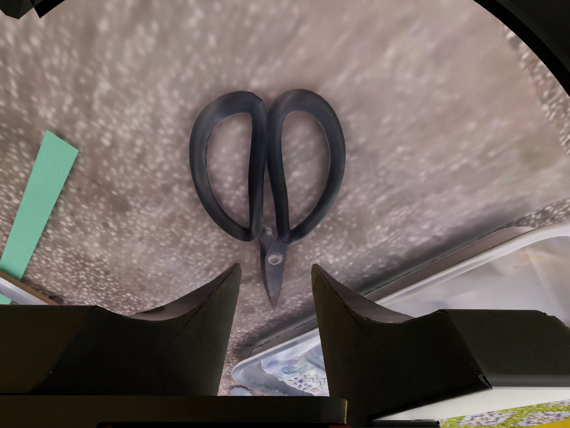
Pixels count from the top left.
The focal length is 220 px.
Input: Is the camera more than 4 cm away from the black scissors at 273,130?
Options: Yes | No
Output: Yes
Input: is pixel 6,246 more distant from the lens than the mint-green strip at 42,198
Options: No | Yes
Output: Yes
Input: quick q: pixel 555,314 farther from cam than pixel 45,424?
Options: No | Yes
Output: Yes
